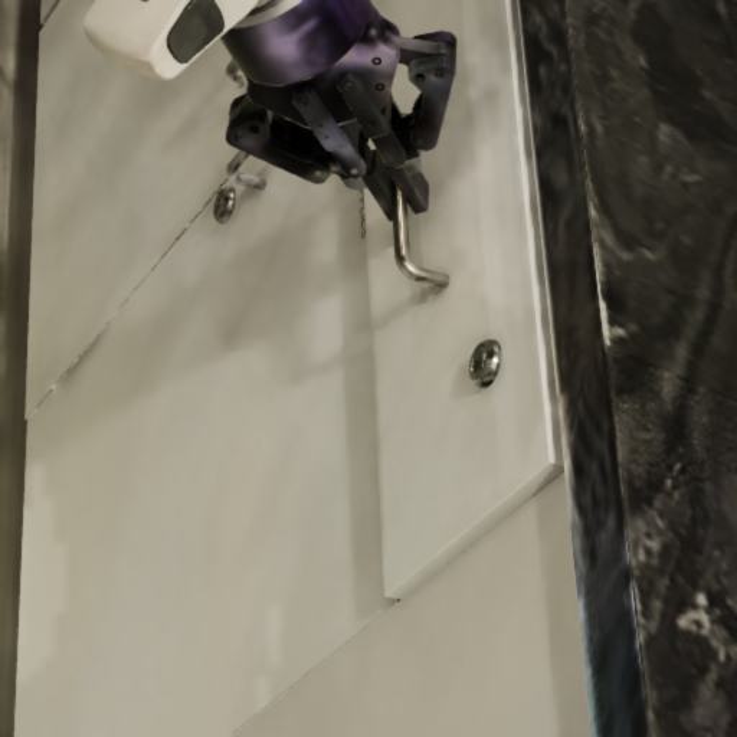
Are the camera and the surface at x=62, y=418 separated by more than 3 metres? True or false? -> False
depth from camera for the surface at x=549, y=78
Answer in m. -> 1.153 metres
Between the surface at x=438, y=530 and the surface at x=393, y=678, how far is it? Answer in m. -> 0.085 metres
